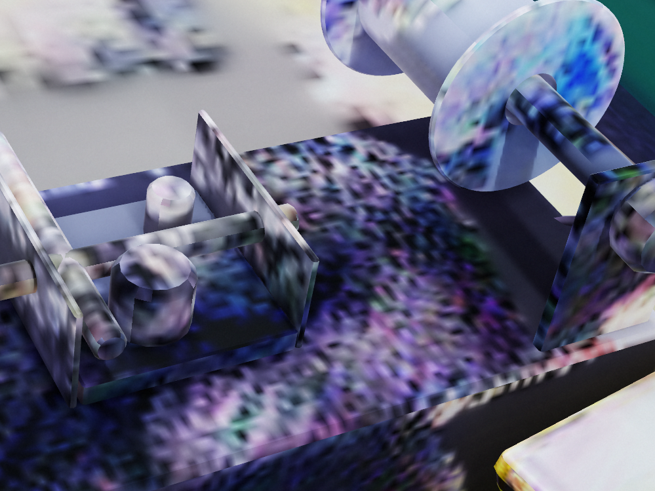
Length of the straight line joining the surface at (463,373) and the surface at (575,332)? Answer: 3.3 centimeters
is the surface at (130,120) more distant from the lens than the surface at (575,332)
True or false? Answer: true
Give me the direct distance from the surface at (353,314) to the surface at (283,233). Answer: 3.3 centimeters
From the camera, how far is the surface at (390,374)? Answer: 35.7 centimeters
